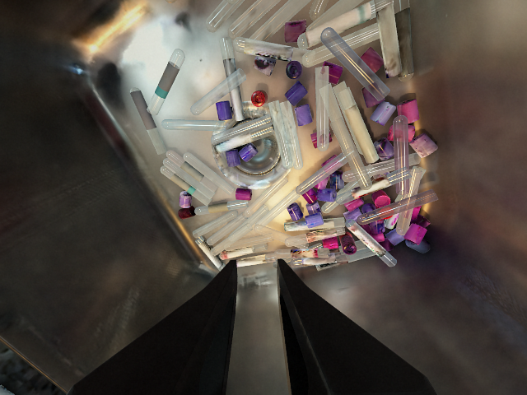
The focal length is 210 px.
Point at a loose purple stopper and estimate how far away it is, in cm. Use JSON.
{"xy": [324, 194], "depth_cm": 24.8}
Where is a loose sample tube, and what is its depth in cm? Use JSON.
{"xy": [379, 169], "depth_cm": 21.8}
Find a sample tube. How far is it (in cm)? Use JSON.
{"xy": [399, 207], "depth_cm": 22.0}
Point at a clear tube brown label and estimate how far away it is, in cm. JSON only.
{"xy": [156, 143], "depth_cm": 26.0}
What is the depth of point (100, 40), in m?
0.229
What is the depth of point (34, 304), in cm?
17.0
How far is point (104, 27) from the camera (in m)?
0.220
